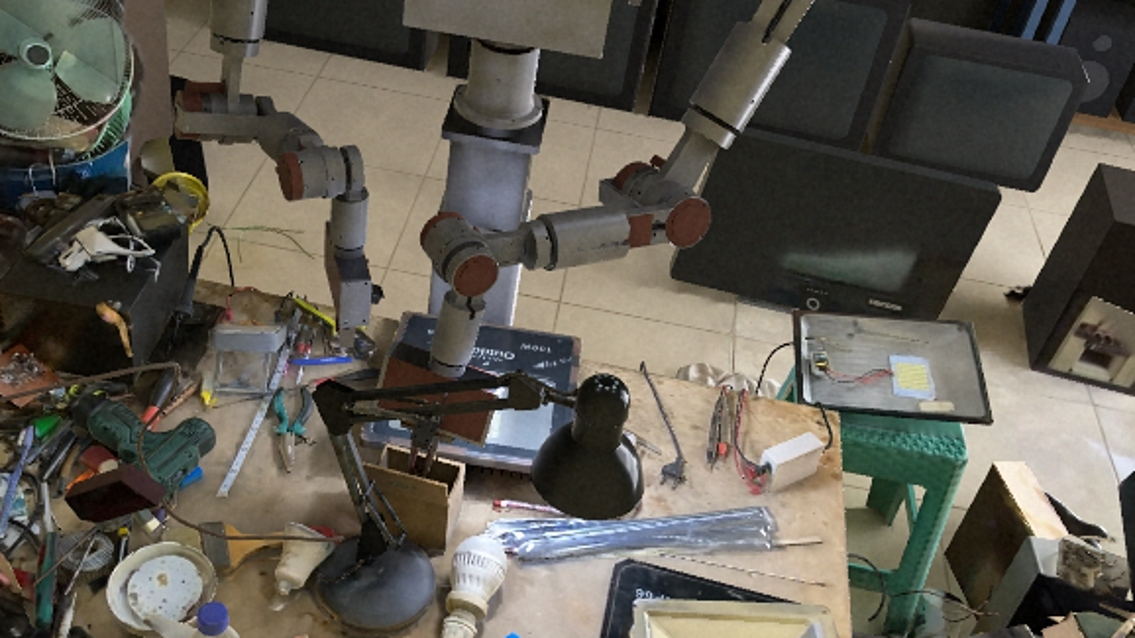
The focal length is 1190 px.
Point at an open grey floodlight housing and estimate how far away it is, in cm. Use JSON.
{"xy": [943, 360], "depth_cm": 230.9}
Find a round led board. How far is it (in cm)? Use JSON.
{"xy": [160, 585], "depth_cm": 146.9}
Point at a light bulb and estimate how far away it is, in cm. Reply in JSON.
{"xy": [476, 582], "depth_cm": 149.3}
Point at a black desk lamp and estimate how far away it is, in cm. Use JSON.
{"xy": [395, 595], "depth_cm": 149.8}
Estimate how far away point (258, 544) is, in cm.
154.8
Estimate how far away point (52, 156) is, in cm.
294.8
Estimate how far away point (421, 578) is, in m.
1.53
